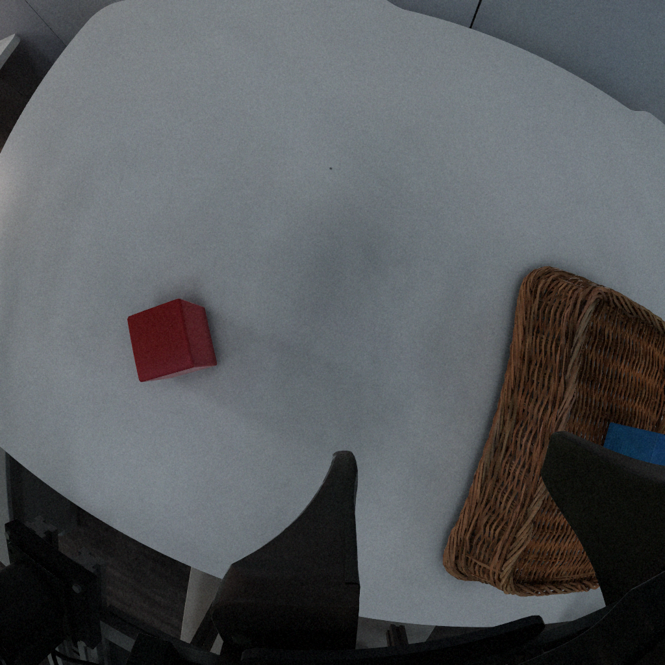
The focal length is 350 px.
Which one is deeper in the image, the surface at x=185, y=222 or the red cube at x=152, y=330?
surface at x=185, y=222

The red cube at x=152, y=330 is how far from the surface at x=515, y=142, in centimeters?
36.7

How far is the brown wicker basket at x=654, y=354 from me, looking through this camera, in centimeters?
20.5

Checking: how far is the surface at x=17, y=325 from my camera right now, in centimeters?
27.8

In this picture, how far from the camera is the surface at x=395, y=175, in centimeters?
27.5

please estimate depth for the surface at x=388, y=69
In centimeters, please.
28.3

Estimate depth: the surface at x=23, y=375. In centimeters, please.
27.5

